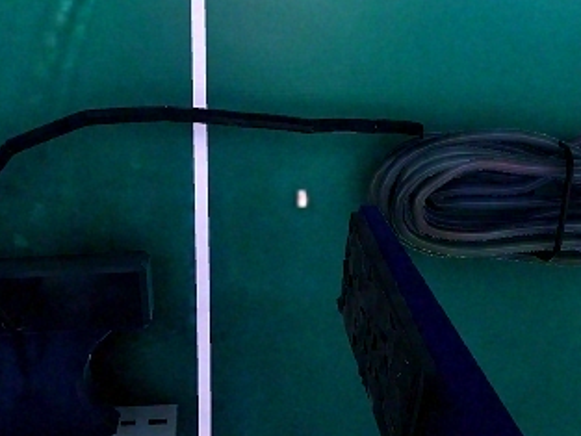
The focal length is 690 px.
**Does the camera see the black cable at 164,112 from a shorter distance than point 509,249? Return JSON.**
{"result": true}

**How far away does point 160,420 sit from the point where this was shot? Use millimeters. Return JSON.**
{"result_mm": 221}

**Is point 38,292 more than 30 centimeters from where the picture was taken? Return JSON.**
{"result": false}

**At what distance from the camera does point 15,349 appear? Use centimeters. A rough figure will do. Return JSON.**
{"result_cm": 20}

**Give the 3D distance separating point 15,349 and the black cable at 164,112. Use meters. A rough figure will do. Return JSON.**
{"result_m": 0.09}

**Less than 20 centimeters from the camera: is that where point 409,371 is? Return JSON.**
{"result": true}

